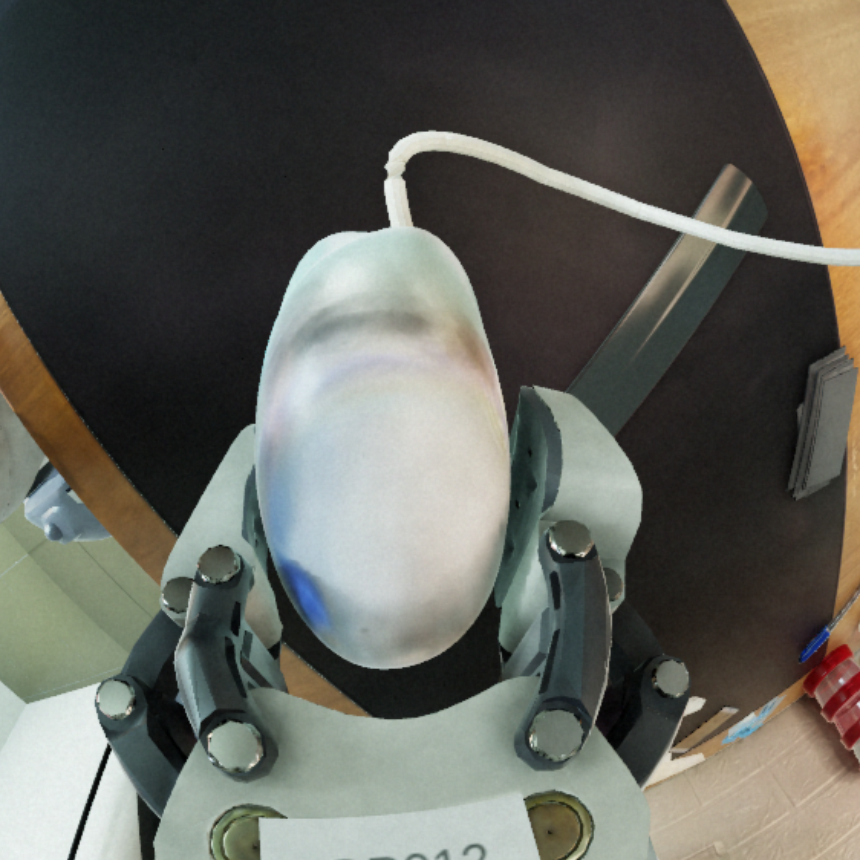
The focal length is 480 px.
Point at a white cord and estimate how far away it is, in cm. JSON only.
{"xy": [577, 188], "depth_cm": 13.8}
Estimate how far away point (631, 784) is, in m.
0.047
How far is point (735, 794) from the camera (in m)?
0.332
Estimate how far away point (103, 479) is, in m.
0.228
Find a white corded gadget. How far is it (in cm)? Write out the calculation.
Location: (380, 591)
Endpoints: (254, 457), (507, 440)
Size in the image = √((507 − 254)² + (457 − 440)²) = 254 px
Actual size ≈ 4.4 cm
Depth = focal length × actual size ÷ size in the image = 480 × 4.4 ÷ 254 = 8.3 cm
